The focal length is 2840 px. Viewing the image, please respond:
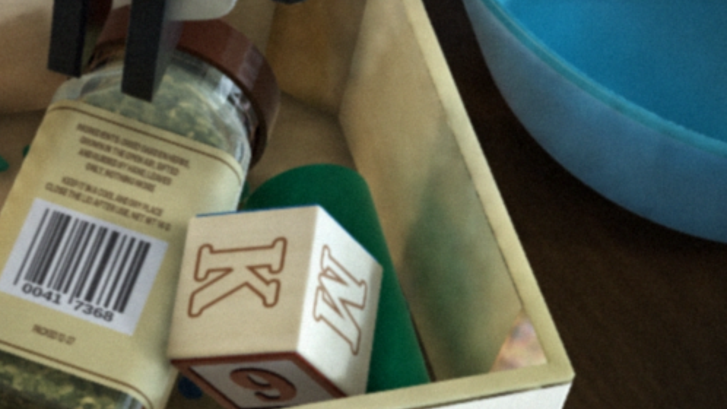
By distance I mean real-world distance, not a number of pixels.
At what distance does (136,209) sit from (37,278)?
0.03 m

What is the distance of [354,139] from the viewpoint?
642 mm

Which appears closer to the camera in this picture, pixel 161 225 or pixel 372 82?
pixel 161 225

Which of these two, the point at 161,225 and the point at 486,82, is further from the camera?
the point at 486,82

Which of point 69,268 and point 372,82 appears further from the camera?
point 372,82

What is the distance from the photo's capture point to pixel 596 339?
0.63 m

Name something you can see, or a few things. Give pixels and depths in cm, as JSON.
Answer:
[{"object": "wooden letter block", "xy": [292, 266], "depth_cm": 54.5}]

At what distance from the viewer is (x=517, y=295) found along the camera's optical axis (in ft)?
1.82

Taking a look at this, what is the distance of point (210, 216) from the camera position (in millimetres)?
560

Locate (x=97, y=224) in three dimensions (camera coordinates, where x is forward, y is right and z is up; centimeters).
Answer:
(56.3, -5.3, -0.4)

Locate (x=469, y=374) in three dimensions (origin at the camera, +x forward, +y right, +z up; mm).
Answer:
(590, 22, -35)

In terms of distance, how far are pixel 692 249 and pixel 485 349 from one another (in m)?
0.09

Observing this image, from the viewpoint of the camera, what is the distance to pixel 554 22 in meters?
0.68

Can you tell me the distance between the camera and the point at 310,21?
2.075 ft

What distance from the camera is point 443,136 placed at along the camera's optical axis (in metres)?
0.58

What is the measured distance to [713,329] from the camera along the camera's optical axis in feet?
2.09

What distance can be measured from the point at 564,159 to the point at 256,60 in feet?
0.26

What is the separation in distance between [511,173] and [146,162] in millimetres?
112
